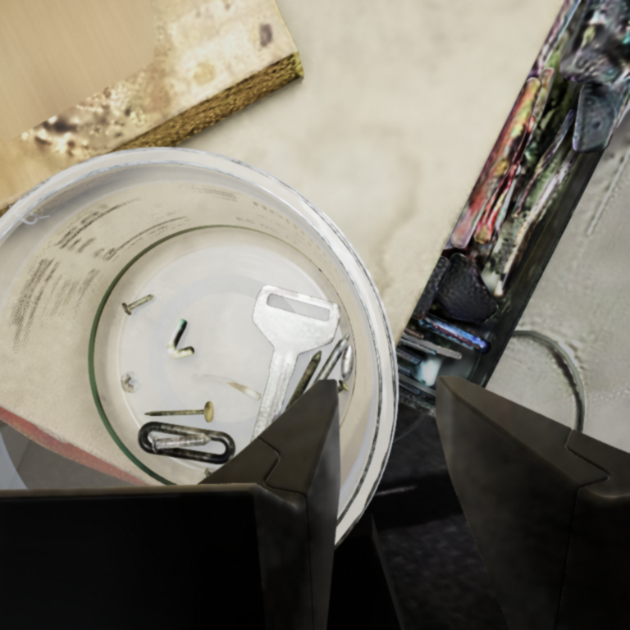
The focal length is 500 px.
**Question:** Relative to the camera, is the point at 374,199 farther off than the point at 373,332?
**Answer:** yep

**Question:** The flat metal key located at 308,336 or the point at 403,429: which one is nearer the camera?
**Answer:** the flat metal key located at 308,336

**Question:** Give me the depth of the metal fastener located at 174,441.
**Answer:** about 18.0 centimetres

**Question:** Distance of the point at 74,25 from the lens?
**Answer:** about 17.1 centimetres

